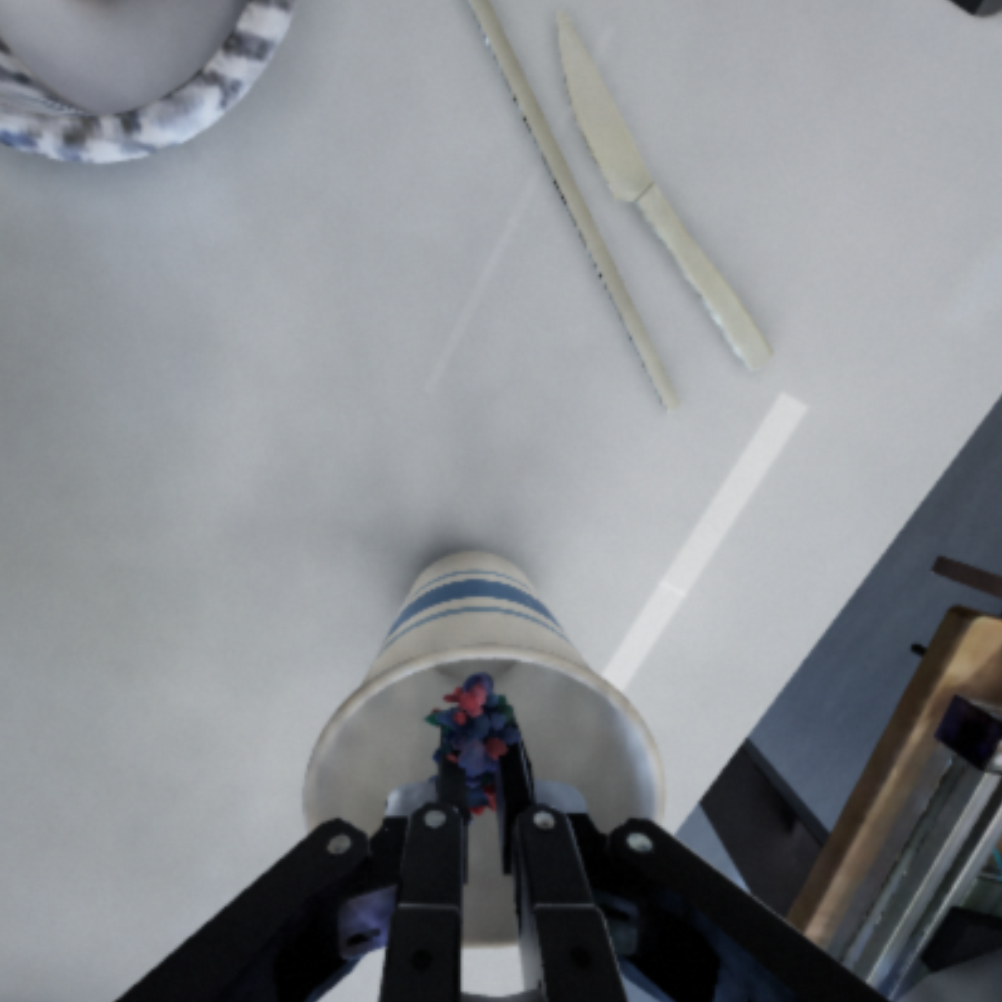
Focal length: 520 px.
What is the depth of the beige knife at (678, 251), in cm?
19.2
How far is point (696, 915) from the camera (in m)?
0.091
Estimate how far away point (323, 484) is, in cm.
22.2
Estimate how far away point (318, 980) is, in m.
0.099
